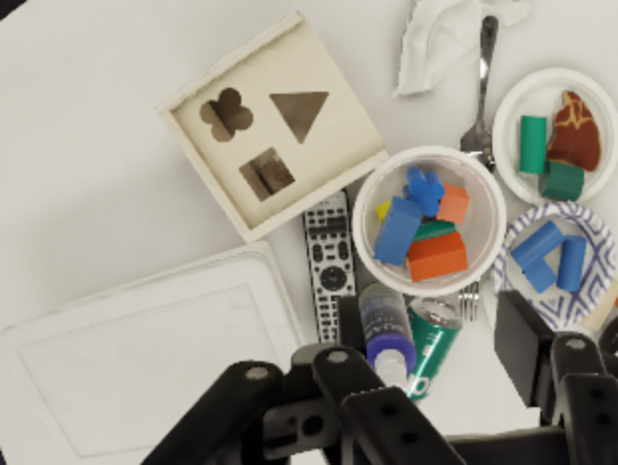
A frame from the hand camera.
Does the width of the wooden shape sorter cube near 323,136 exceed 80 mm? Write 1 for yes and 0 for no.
1
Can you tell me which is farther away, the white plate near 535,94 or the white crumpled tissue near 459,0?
the white plate
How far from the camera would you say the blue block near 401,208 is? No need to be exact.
51 cm
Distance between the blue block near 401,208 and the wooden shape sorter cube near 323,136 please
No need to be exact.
12 cm
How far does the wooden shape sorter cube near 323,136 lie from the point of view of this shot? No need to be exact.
43 cm
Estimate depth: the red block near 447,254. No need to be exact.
53 cm
